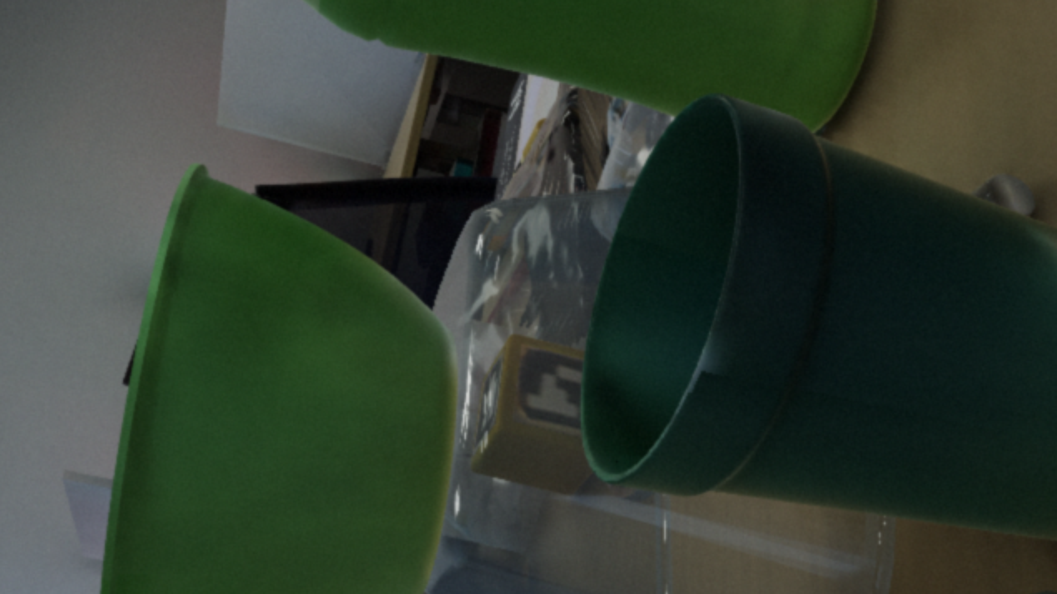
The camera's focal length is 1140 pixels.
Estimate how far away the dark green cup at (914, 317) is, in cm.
19.6
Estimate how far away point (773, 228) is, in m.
0.176
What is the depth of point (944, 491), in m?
0.191
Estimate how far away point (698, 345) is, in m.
0.246
